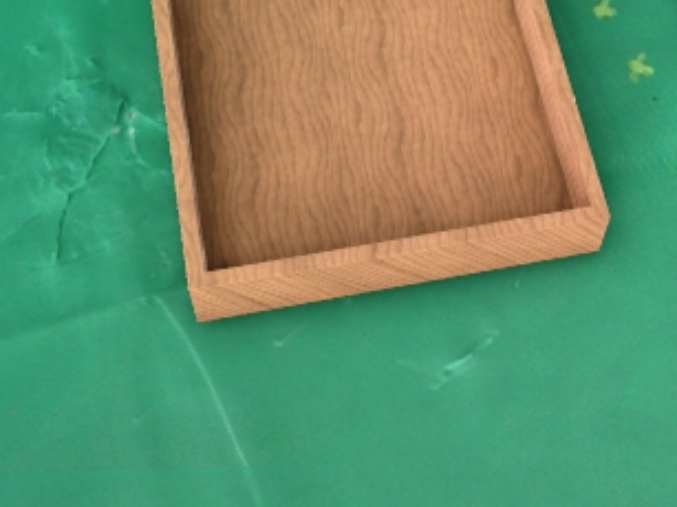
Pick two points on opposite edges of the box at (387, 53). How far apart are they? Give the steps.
Real span ≈ 20.8 cm
Opposite edges: (161, 83), (555, 32)
Apparent span = sqrt((555 - 161)^2 + (83 - 32)^2) = 397 px
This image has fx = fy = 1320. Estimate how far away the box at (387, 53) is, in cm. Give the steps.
Distance from the camera = focal length * real span / apparent span = 1320 * 20.8 / 397 = 69.2 cm
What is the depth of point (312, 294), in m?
0.656
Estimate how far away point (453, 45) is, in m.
0.747
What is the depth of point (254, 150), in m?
0.699
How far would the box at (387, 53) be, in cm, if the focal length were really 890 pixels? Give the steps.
Distance from the camera = focal length * real span / apparent span = 890 * 20.8 / 397 = 46.6 cm
